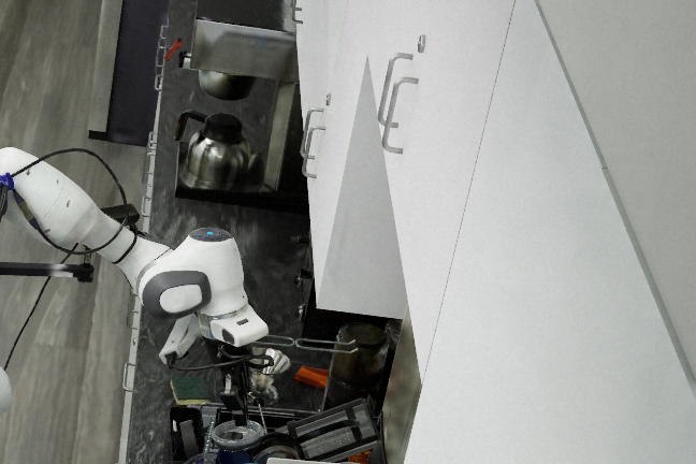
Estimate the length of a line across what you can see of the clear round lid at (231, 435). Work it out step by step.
Real size ≈ 8.7 cm
Edges: (211, 435), (263, 435)
Apparent size = 263 - 211 = 52 px
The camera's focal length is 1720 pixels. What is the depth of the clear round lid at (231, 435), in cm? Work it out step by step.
Distance = focal length * real size / apparent size = 1720 * 8.7 / 52 = 287.8 cm
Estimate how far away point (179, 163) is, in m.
4.354
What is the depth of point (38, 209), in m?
2.695
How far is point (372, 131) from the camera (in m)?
2.844
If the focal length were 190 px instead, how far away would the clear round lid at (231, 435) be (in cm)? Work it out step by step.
Distance = focal length * real size / apparent size = 190 * 8.7 / 52 = 31.8 cm
